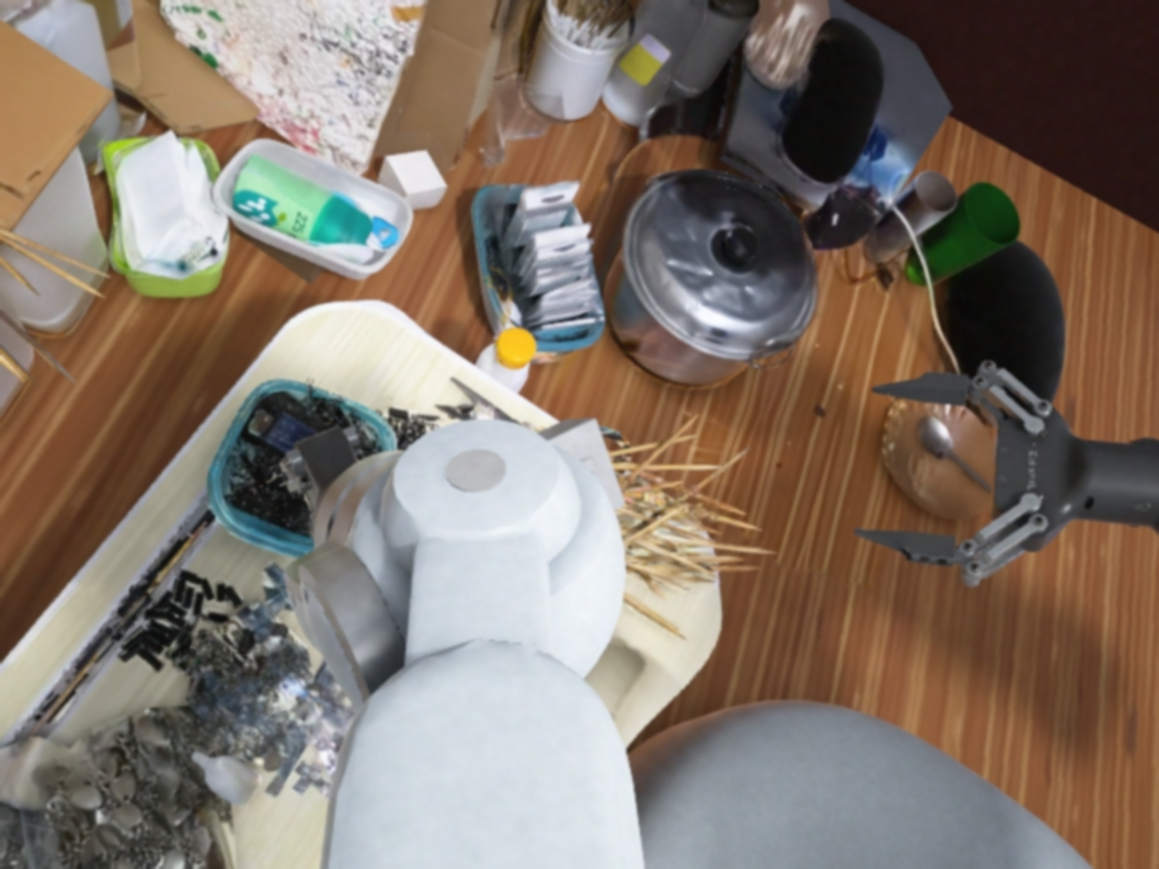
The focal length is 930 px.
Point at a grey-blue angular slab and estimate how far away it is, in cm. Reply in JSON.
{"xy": [874, 85], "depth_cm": 127.8}
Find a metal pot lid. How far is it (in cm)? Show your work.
Position in the image: (740, 291)
Edges: (649, 187), (797, 334)
Apparent size = sqrt((797 - 649)^2 + (334 - 187)^2) = 209 px
Real size: about 23.6 cm
Distance from the camera = focal length * real size / apparent size = 930 * 23.6 / 209 = 105.0 cm
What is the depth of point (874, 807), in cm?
74.5
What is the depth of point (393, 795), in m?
0.21
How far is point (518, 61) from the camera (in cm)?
124.5
